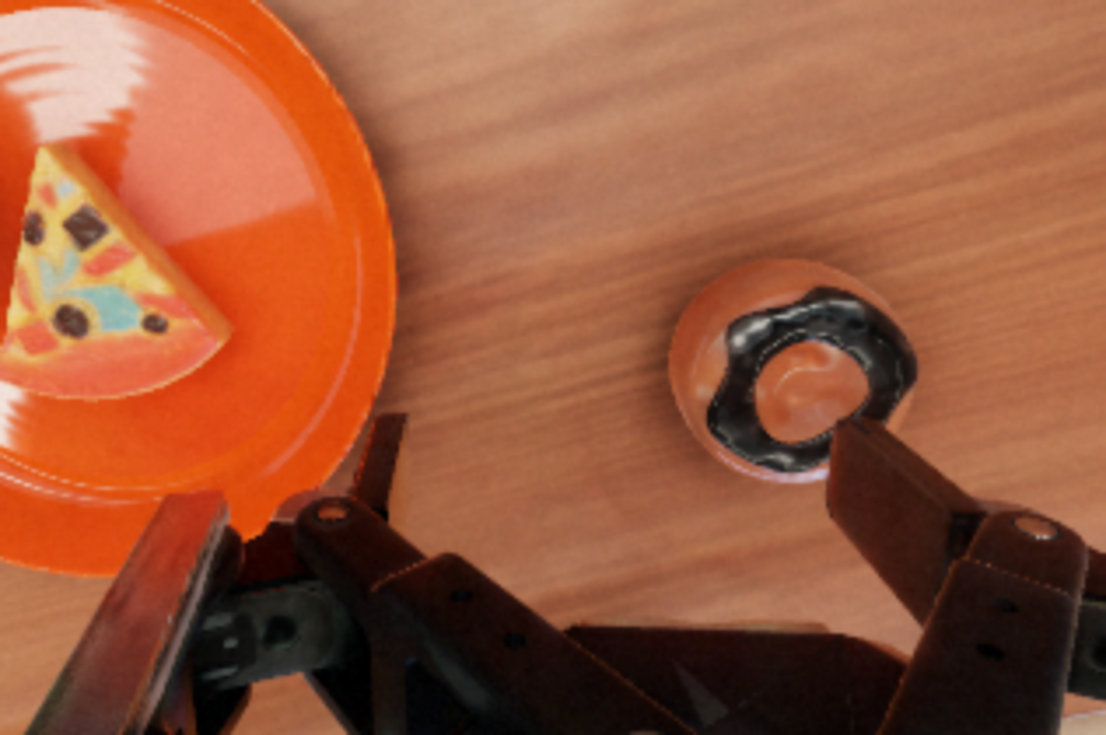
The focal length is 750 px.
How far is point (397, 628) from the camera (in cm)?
8.5
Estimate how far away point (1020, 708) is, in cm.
6.9
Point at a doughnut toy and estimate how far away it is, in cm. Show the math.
Pixel: (792, 351)
Opposite edges: (693, 430), (885, 303)
Span in pixels = sqrt((885 - 693)^2 + (430 - 303)^2) = 230 px
True span: about 5.7 cm
Distance = focal length * true span / span in pixels = 750 * 5.7 / 230 = 18.6 cm
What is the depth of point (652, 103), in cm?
20.0
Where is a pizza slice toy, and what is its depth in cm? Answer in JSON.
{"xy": [120, 320], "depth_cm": 20.2}
